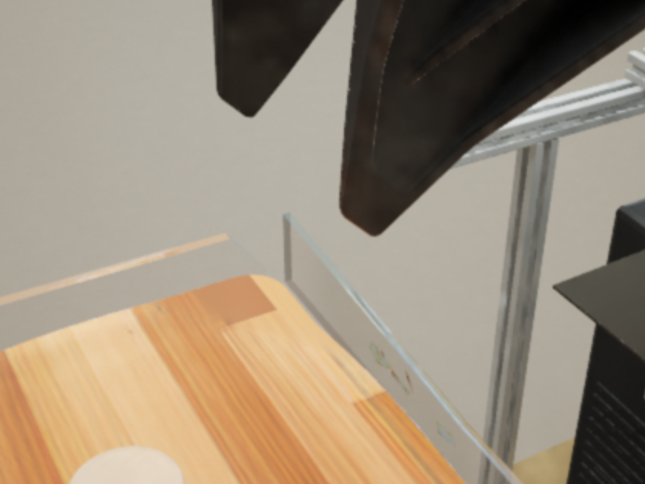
Input: Is the camera closer to the surface at <380, 157> than to the surface at <39, 394>?
Output: Yes
Input: Is the surface at <378, 94> less than 0.1 m away from where the picture was taken?
Output: No
Input: For this image, determine the depth of the surface at <592, 19>. Tell me briefly.
Output: About 0.210 m.
Input: What distance is the surface at <527, 129> from the camera at? Tell me briefly.
Output: Roughly 0.699 m from the viewpoint.
Input: how far away is the surface at <616, 355> from the camera in this shot
Tell me briefly.
Output: Somewhere near 0.762 m.
Input: The surface at <395, 217>: less than 0.56 m from camera?
Output: Yes
